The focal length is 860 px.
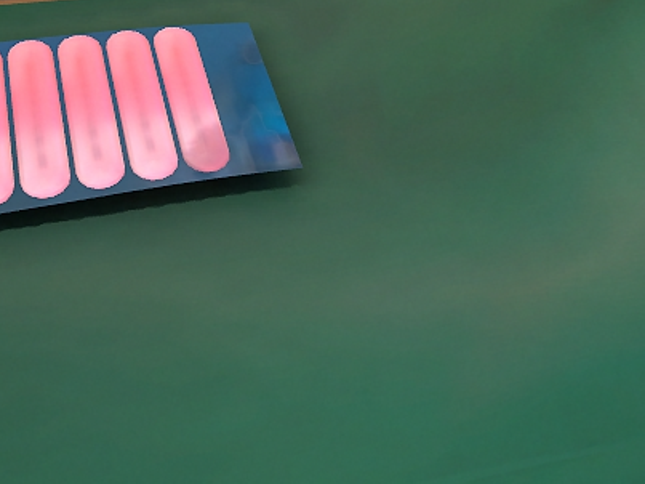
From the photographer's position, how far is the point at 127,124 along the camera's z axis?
20.0 centimetres

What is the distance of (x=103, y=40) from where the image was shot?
0.714 feet

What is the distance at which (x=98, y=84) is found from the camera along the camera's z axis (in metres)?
0.207

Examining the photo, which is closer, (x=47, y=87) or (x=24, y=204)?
(x=24, y=204)

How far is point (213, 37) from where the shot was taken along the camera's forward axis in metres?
0.224

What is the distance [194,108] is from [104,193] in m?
0.032

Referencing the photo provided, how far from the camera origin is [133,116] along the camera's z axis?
0.202 meters

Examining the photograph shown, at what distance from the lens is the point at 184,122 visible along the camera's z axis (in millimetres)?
202

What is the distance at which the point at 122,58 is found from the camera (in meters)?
0.213

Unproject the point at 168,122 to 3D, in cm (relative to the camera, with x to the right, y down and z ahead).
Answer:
(-3.6, -2.8, 20.3)

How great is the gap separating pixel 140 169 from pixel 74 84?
0.032 meters

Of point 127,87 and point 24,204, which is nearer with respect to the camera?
point 24,204

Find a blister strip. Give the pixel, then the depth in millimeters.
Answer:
(92, 96), 204 millimeters

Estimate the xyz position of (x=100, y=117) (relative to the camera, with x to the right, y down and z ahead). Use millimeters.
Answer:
(-52, -29, 201)

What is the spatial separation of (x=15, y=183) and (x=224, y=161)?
0.046 m

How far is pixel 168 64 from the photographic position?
0.214 meters

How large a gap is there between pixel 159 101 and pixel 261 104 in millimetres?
25
